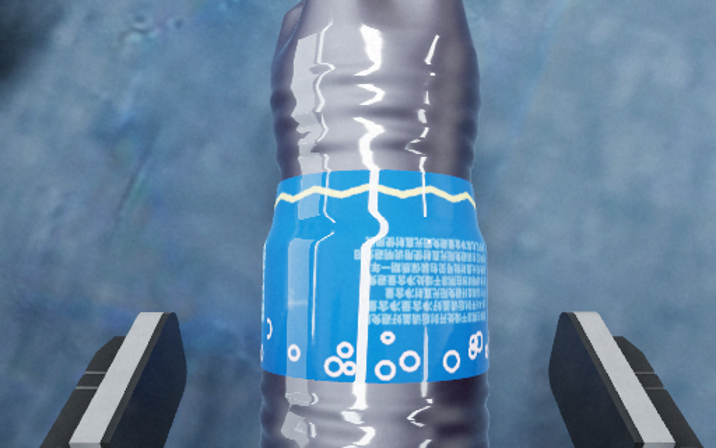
How far are the pincers' tips from pixel x=132, y=42 (meters)? 0.118 metres
Determine whether pixel x=252, y=381 is positioned to the right of the gripper in the frame. no
How far is pixel x=588, y=17 from my fingertips (meters)? 0.121 metres
Gripper-frame vertical error to pixel x=252, y=381 (meters)? down by 0.035 metres
How far ahead of the fingertips is pixel x=252, y=381, measured along the gripper's pointing direction (meters)? 0.018 metres
